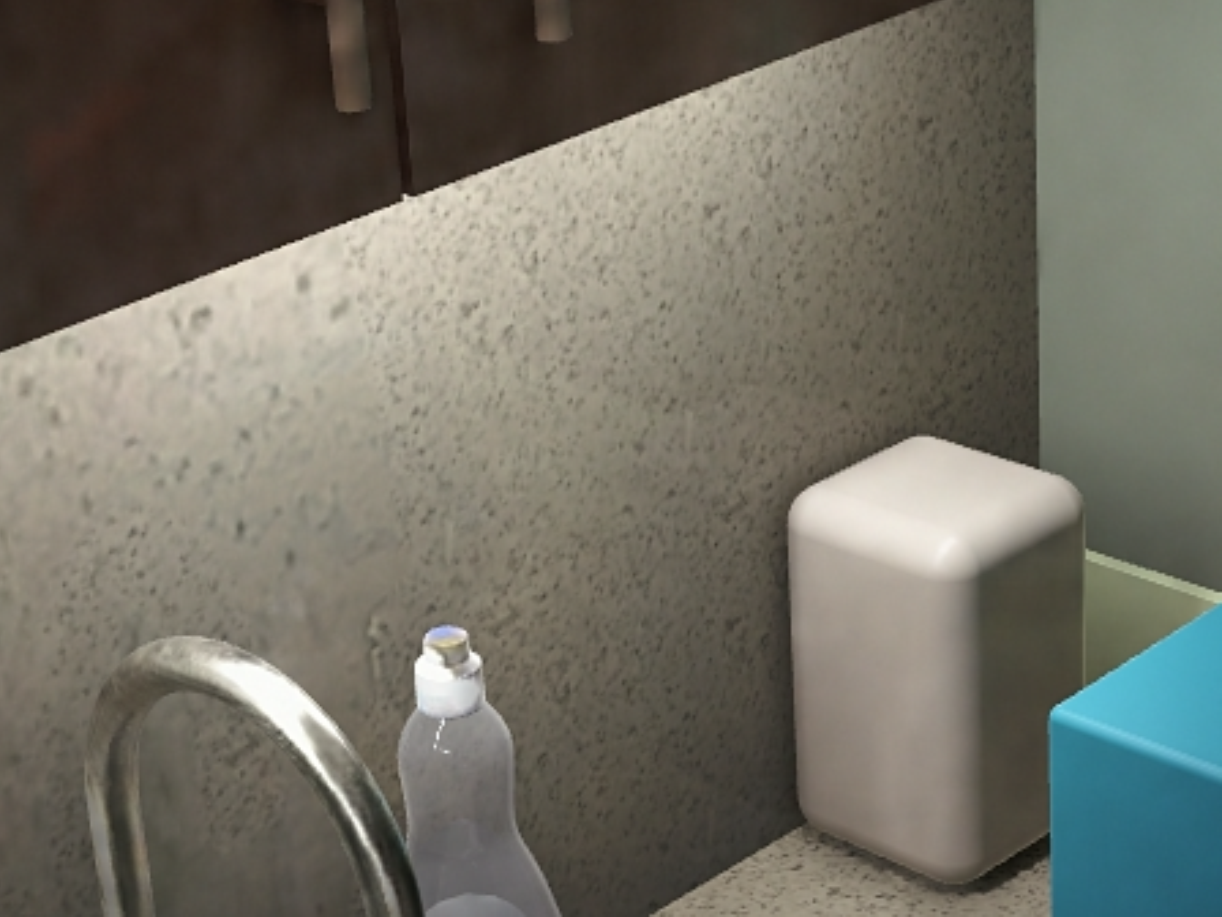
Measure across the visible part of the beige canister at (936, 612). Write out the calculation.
Physical size ≈ 24.3 cm
Opposite edges: (936, 440), (936, 881)
Size in the image = 881 - 440 = 441 px
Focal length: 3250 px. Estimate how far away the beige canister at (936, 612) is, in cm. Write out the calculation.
Distance = focal length * physical size / size in the image = 3250 * 24.3 / 441 = 179.1 cm
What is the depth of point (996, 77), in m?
1.832
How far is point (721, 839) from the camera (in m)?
1.820
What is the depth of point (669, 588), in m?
1.738
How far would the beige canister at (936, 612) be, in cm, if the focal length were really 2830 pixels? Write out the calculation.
Distance = focal length * physical size / size in the image = 2830 * 24.3 / 441 = 155.9 cm
